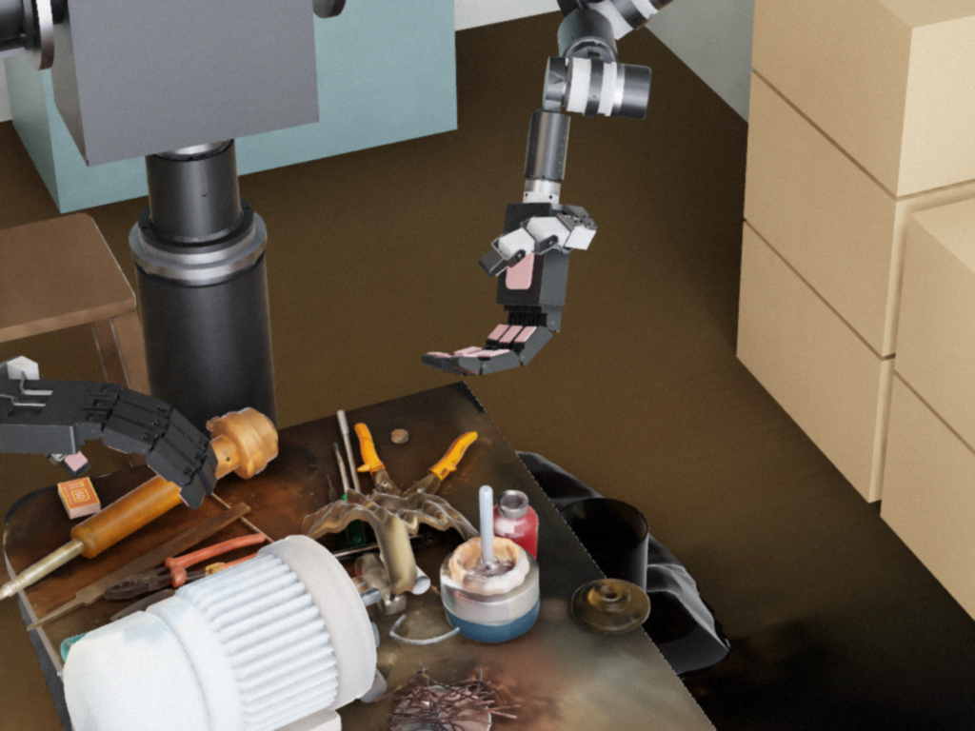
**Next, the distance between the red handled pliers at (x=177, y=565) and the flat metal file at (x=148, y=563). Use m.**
About 0.04 metres.

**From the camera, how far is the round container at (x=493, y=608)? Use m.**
About 2.81 metres.

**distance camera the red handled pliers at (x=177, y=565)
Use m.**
About 2.95 metres.

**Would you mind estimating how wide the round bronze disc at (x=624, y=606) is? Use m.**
About 0.09 metres.

